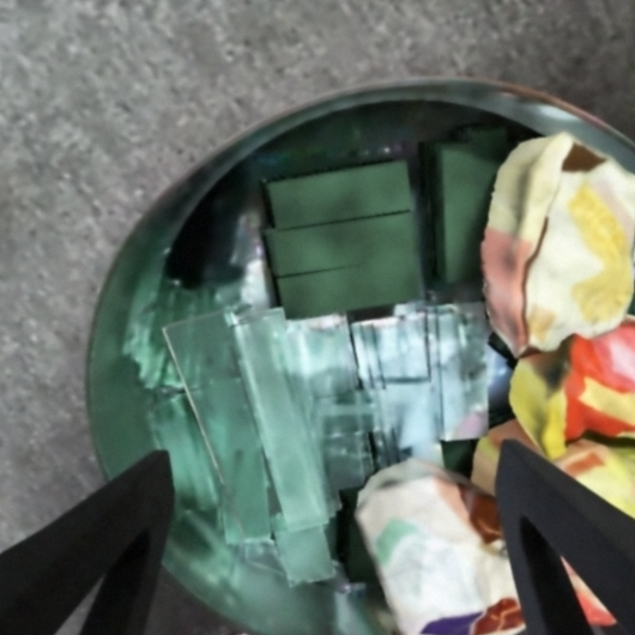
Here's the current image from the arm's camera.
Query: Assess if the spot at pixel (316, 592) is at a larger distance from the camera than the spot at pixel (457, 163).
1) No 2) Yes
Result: 2
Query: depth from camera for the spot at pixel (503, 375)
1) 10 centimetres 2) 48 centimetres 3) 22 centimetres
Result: 3
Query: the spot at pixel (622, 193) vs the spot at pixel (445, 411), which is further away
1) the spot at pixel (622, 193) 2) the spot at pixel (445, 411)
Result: 2
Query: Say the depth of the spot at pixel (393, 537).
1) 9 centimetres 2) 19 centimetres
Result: 2
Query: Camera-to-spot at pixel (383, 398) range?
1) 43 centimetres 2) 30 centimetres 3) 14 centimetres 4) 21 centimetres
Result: 4
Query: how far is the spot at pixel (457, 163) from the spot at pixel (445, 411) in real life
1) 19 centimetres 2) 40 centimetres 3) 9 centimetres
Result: 3
